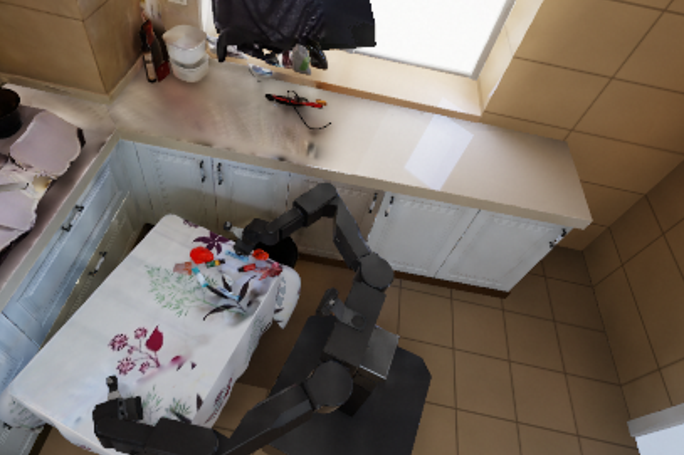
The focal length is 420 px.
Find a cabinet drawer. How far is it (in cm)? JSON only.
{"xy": [69, 245], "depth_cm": 163.8}
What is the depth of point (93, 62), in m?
1.711
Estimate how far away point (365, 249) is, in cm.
145.3
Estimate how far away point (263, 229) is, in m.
1.458
